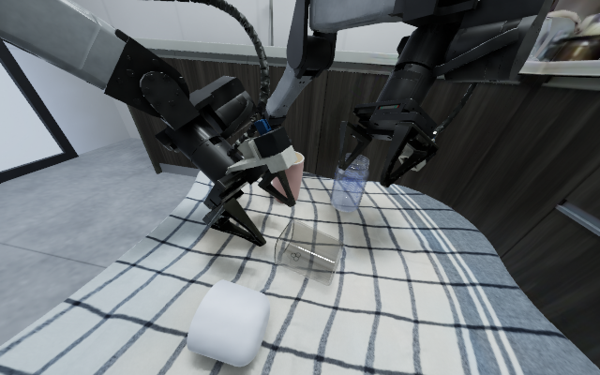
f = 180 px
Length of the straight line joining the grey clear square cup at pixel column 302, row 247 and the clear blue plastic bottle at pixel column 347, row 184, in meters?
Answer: 0.176
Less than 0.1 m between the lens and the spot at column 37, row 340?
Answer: No
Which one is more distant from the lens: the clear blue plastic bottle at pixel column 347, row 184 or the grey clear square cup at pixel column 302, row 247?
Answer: clear blue plastic bottle
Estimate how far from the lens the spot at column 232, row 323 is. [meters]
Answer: 0.176
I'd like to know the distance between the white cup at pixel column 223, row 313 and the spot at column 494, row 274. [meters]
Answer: 0.427
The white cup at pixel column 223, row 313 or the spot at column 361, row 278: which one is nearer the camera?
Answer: white cup at pixel column 223, row 313
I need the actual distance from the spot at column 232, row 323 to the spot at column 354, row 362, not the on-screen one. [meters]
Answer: 0.147
